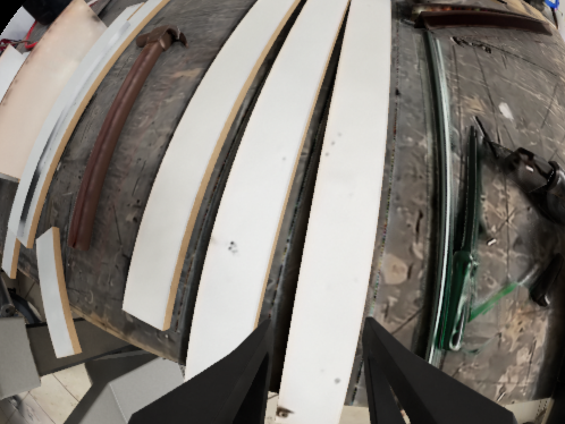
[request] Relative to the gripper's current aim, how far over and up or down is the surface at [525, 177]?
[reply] Right: 245 millimeters, up: 53 millimeters
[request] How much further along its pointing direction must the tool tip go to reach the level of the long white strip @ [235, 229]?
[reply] About 133 millimeters
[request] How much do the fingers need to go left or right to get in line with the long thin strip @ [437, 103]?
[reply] Right: 140 millimeters
